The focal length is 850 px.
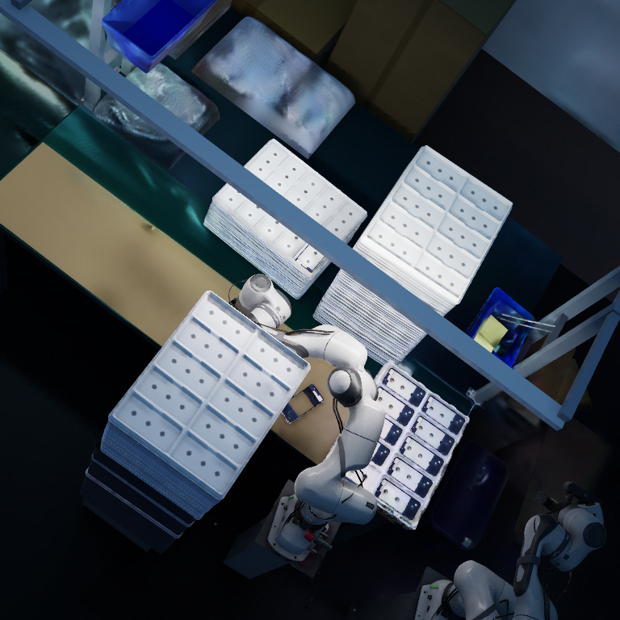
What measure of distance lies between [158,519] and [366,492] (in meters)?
0.748

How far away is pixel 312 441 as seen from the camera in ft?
10.044

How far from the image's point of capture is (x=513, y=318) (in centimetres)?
312.3

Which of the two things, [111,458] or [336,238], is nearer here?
[336,238]

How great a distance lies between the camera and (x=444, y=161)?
2.971 metres

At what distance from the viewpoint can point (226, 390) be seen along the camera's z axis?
2.388m

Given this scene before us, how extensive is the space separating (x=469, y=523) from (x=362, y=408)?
1226 mm

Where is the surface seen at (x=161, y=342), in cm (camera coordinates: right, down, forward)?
(-52.6, 11.6, 303.7)

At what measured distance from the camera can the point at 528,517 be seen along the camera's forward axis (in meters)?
4.030

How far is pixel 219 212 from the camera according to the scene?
123.90 inches

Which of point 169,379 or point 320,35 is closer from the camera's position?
point 169,379

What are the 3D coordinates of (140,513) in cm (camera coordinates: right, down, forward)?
(-56.8, 67.9, 285.6)

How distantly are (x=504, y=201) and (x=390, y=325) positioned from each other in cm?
59.0

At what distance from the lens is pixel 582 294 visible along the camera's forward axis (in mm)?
2906

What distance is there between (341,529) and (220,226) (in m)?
1.395

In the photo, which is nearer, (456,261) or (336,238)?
(336,238)

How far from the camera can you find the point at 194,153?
7.694ft
